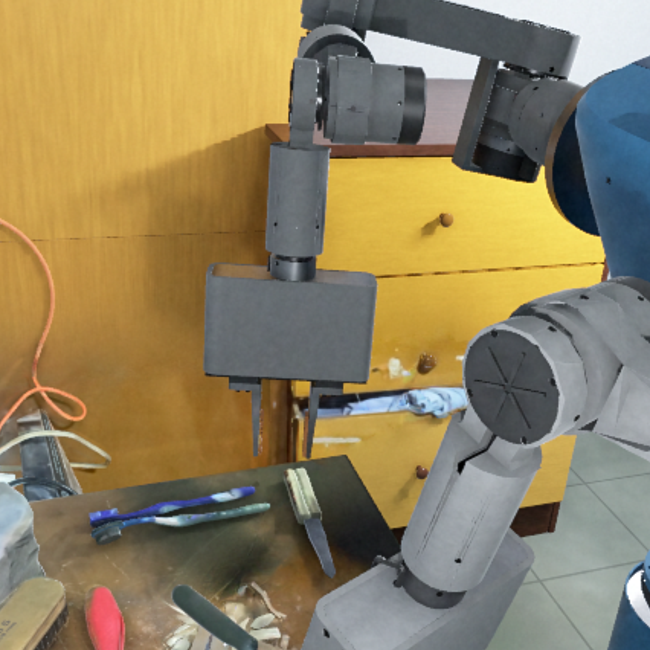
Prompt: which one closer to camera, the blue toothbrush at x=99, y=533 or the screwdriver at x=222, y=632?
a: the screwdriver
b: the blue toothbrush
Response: a

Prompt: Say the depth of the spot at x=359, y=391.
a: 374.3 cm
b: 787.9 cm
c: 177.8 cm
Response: c

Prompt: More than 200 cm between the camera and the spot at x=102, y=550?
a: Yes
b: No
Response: b

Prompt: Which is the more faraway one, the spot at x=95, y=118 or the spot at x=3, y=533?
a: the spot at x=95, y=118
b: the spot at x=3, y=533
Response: a

